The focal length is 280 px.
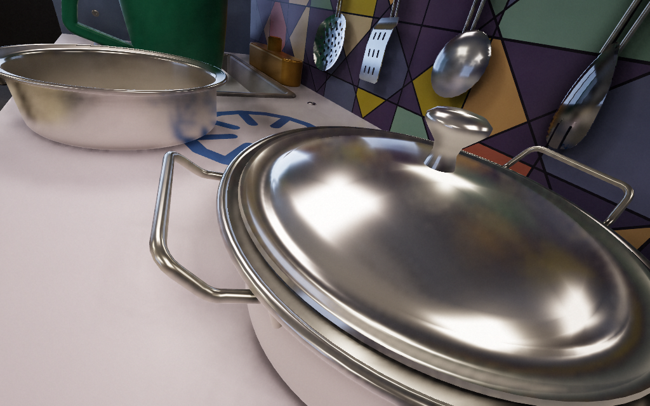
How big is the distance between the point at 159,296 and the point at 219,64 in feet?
0.898

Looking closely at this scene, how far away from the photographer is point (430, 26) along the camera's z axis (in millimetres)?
180

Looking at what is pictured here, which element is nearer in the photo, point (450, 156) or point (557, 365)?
point (557, 365)

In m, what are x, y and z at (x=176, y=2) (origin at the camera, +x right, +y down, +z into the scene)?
(-0.119, -0.160, 0.223)

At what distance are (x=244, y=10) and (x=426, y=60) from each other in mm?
348

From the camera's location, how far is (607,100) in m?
0.119

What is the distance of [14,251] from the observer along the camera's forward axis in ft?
0.250

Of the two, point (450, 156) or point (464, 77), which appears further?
point (464, 77)

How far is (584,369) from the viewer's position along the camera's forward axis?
0.038 m

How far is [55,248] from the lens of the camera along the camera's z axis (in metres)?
0.079

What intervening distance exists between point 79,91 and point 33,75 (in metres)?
0.072

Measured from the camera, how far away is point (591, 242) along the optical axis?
0.198 feet

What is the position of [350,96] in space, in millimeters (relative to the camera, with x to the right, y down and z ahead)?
(23, -98, 258)

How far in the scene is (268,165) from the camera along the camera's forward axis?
71mm

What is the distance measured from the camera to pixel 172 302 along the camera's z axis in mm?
72

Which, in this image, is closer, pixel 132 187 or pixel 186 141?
pixel 132 187

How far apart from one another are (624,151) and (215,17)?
0.293 metres
